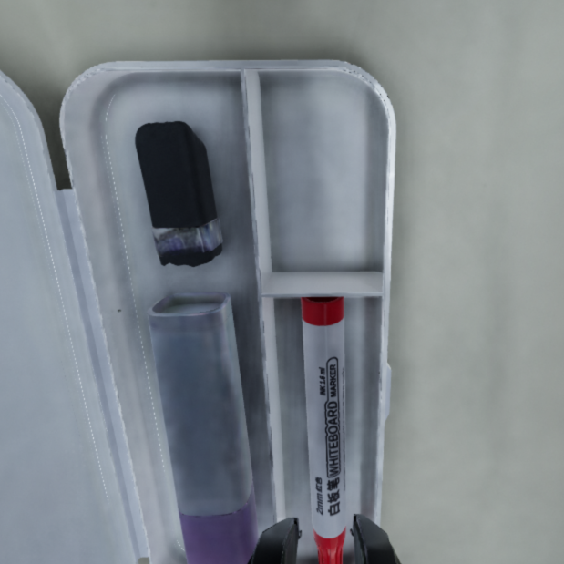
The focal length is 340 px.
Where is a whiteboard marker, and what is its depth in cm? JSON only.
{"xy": [313, 310], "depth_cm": 10.5}
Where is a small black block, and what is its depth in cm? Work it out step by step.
Pixel: (189, 169)
Endpoints: (166, 122), (193, 266)
Size in pixels = sqrt((193 - 166)^2 + (266 - 122)^2) = 147 px
Actual size ≈ 4.0 cm
Depth = focal length * actual size / size in pixels = 340 * 4.0 / 147 = 9.3 cm
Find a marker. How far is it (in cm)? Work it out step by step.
Pixel: (210, 446)
Endpoints: (187, 292), (214, 514)
Size in pixels = sqrt((214 - 187)^2 + (514 - 292)^2) = 224 px
Actual size ≈ 7.9 cm
Depth = focal length * actual size / size in pixels = 340 * 7.9 / 224 = 12.0 cm
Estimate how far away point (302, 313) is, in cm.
10.9
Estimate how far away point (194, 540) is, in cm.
12.2
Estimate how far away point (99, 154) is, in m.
0.10
